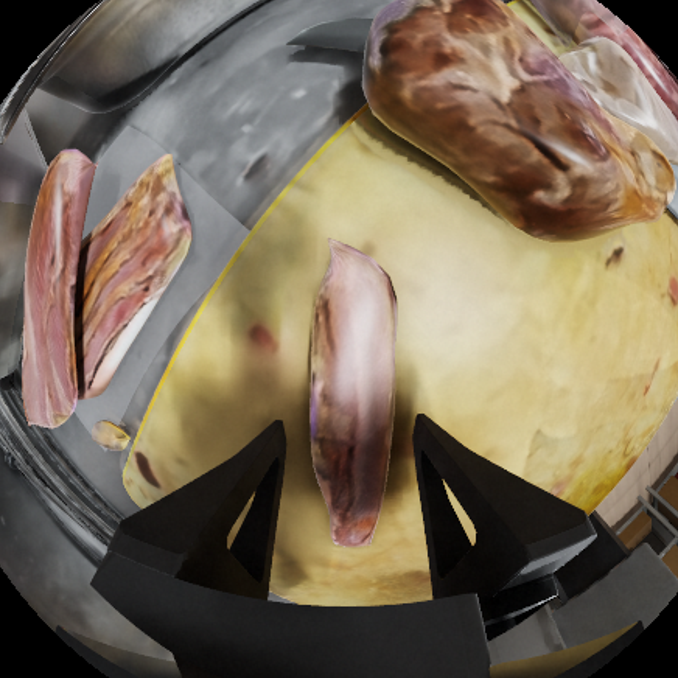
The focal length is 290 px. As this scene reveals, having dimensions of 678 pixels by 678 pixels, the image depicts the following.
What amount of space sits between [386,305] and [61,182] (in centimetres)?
16.3

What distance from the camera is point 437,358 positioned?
114 millimetres

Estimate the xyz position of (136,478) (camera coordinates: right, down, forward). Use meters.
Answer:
(-0.137, 0.093, 0.144)

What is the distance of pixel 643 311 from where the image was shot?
0.326 ft

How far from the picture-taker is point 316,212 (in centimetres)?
10.6

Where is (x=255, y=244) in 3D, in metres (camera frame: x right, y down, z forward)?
(-0.034, -0.038, 0.110)

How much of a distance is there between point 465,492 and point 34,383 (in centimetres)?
22.2

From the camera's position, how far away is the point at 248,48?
0.329 ft

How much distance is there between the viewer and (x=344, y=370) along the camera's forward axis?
4.12 inches

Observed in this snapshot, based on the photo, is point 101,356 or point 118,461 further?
point 118,461

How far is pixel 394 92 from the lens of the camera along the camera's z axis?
6.6 centimetres

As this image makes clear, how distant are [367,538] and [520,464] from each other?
91 millimetres

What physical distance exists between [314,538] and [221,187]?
0.197m

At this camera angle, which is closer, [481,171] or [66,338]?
[481,171]

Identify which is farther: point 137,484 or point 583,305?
point 137,484

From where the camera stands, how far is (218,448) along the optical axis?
131 millimetres

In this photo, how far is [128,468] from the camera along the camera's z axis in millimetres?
143
